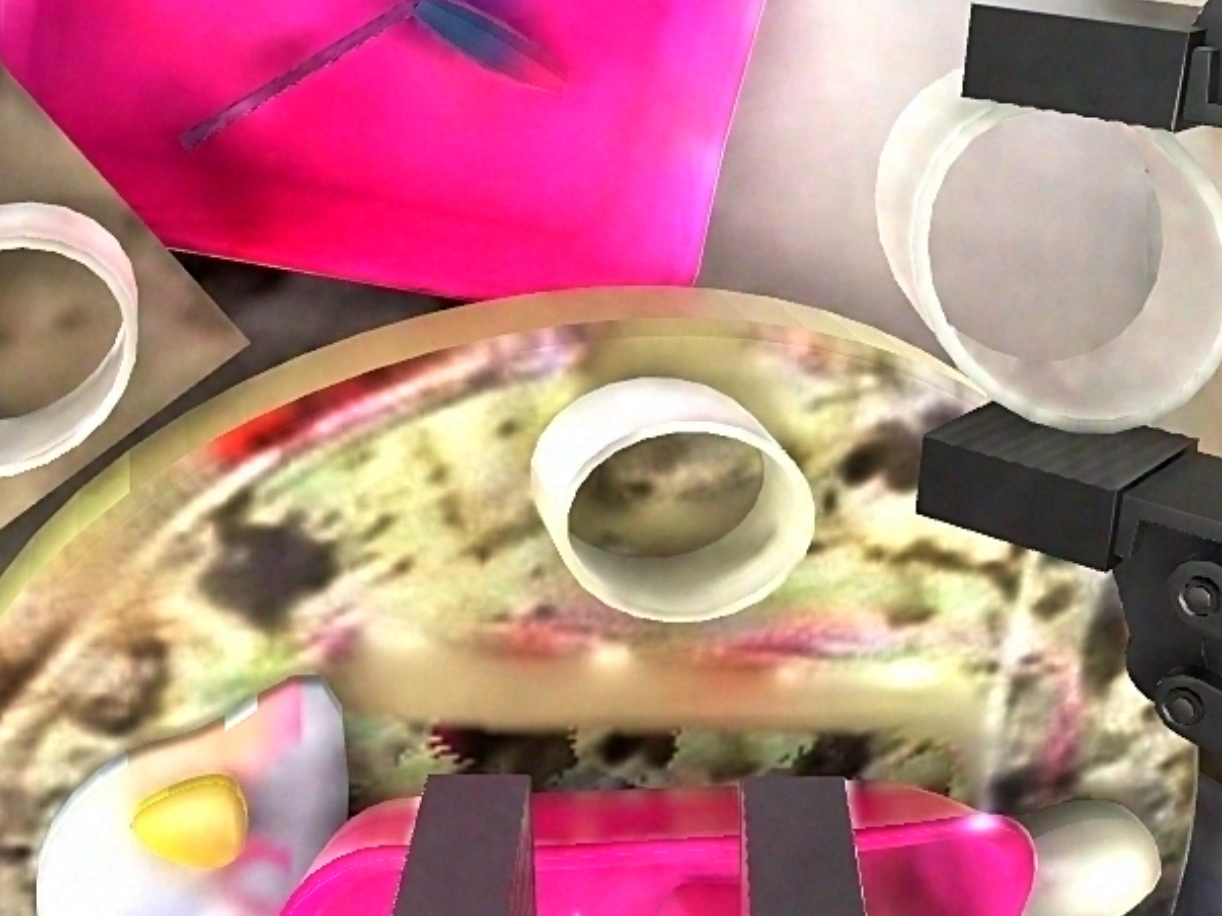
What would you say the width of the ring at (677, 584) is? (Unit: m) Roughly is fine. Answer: 0.03 m
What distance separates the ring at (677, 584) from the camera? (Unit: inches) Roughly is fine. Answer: 10 in
